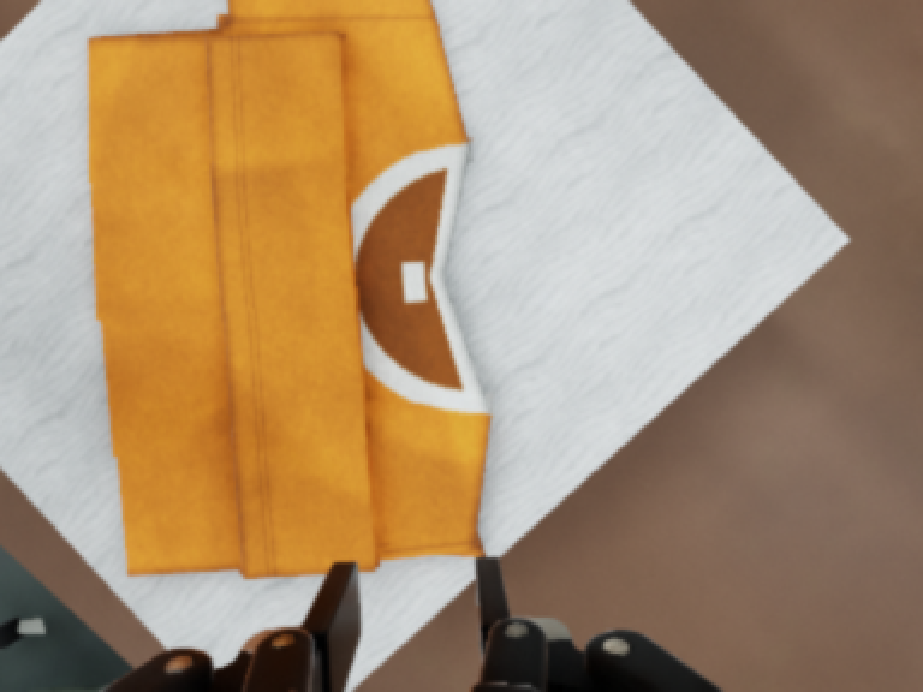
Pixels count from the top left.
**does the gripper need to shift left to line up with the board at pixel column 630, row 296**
No

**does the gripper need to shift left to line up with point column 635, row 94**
No

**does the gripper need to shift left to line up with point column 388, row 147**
Yes

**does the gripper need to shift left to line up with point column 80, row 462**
Yes

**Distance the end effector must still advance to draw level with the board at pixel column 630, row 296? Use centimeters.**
About 14.6 centimeters

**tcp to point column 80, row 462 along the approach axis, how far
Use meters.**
About 0.150 meters

